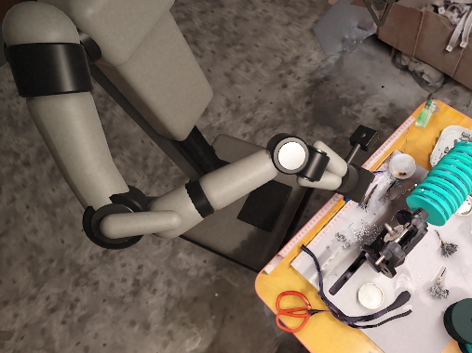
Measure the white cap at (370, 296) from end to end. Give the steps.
Physical size ~ 5.2 cm
Endpoints: (370, 283), (370, 309)
Size in the image = 309 - 283 = 26 px
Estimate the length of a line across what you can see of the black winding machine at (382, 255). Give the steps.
Physical size ~ 6.2 cm
Endpoints: (369, 245), (396, 266)
Size in the image = sqrt((396 - 369)**2 + (266 - 245)**2) = 34 px
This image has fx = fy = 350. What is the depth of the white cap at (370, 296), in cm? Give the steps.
Distance = focal length * physical size / size in the image = 350 * 5.2 / 26 = 70.0 cm
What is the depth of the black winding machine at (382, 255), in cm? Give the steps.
Distance = focal length * physical size / size in the image = 350 * 6.2 / 34 = 63.8 cm
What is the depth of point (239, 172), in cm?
56.0
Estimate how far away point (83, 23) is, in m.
0.531
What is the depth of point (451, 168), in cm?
62.8
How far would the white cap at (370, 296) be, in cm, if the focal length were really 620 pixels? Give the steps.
Distance = focal length * physical size / size in the image = 620 * 5.2 / 26 = 124.0 cm
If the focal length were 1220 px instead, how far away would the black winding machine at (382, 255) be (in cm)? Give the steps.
Distance = focal length * physical size / size in the image = 1220 * 6.2 / 34 = 222.5 cm
